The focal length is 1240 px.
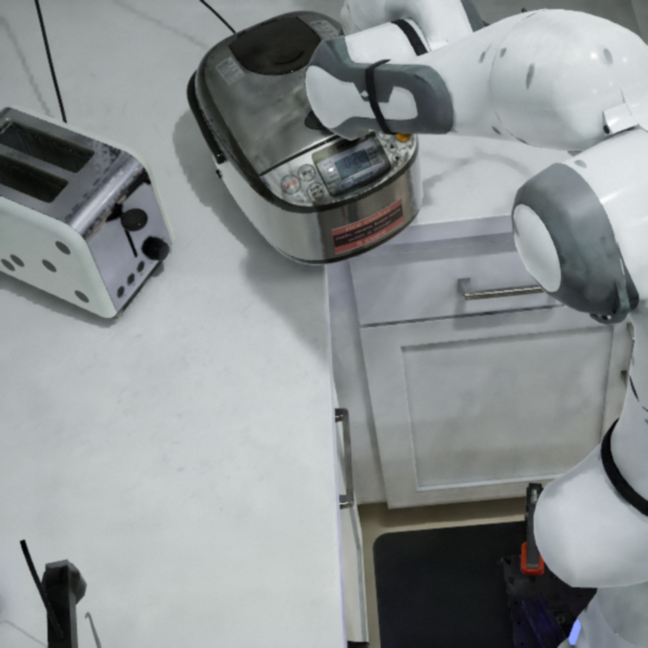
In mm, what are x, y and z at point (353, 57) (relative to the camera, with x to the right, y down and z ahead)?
(28, -252, 1175)

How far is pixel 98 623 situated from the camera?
4.480 ft

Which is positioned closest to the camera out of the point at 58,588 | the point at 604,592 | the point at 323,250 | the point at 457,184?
the point at 58,588

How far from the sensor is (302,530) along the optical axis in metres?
1.403

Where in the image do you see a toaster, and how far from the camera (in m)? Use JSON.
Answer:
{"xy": [61, 189], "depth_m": 1.541}

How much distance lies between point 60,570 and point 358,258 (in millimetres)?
808

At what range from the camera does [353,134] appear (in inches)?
47.51

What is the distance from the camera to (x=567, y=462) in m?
2.227

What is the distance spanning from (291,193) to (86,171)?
0.825ft

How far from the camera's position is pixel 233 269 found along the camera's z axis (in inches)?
64.67

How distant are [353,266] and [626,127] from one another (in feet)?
2.841

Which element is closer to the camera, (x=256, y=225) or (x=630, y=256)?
(x=630, y=256)

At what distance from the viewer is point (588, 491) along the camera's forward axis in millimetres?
1056

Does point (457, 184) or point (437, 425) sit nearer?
point (457, 184)

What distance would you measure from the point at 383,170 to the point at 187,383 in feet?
1.166

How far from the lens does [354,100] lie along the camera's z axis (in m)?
1.155

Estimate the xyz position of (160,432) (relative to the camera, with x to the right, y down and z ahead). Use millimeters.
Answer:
(-198, 132, 1504)

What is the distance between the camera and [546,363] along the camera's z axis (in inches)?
77.73

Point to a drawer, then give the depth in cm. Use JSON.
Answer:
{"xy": [344, 416], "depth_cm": 166.2}
